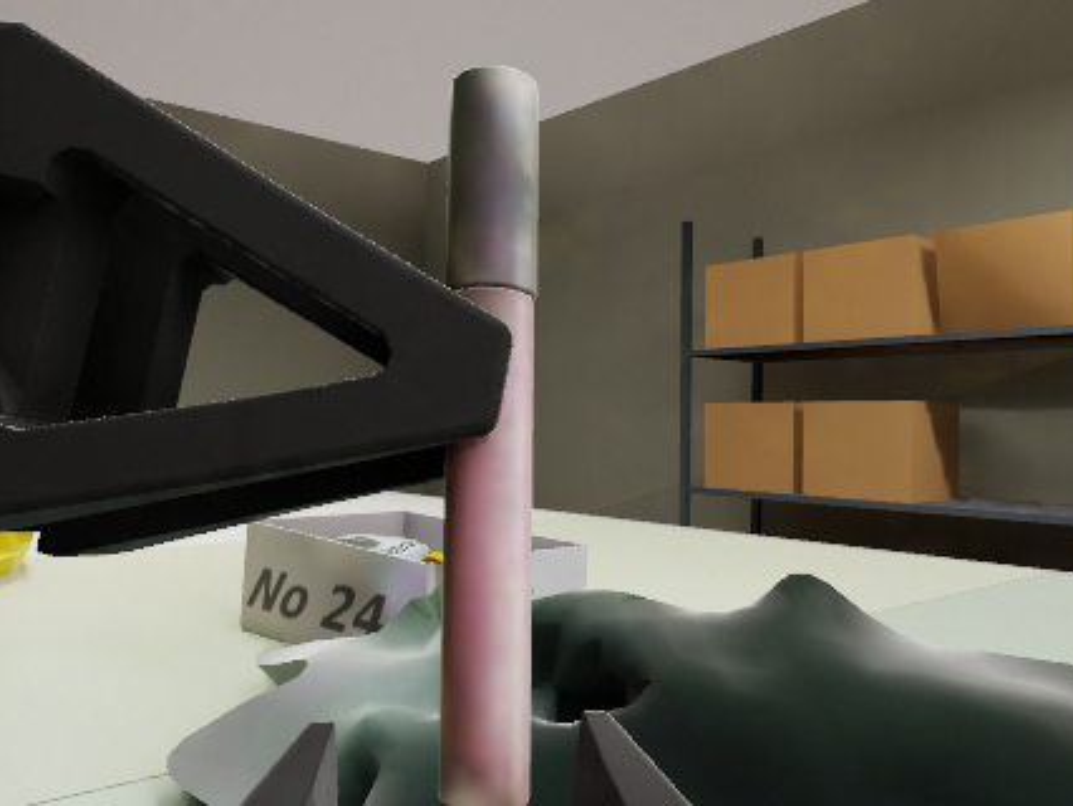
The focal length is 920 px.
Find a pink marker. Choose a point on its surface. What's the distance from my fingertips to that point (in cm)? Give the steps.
Where the fingertips would meet: at (456, 757), depth ≈ 11.1 cm
Pink marker: at (494, 769), depth ≈ 11.5 cm
Ahead = object depth − fingertip depth = 11.5 − 11.1 = 0.4 cm
Right of the fingertips ≈ 0.5 cm
Down from the fingertips ≈ 0.3 cm
Distance = √(ahead² + right² + down²) = √(0.4² + 0.5² + 0.3²) = 0.7 cm
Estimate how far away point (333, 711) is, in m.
0.64
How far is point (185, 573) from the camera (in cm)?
157.6
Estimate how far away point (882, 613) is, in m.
1.31
